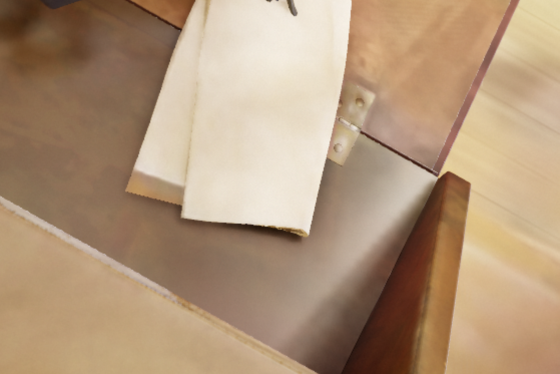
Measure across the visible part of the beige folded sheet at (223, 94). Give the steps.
Real span ≈ 11.7 cm
Edge pixels: (164, 77), (333, 125)
Apparent span = √((333 − 164)² + (125 − 77)²) = 176 px
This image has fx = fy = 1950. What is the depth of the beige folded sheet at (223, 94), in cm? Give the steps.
Distance from the camera = focal length × real span / apparent span = 1950 × 11.7 / 176 = 129.6 cm
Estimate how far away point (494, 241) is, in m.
2.205
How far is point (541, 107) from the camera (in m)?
2.249
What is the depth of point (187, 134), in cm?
128.9
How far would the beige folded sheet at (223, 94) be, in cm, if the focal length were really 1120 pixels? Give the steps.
Distance from the camera = focal length × real span / apparent span = 1120 × 11.7 / 176 = 74.5 cm
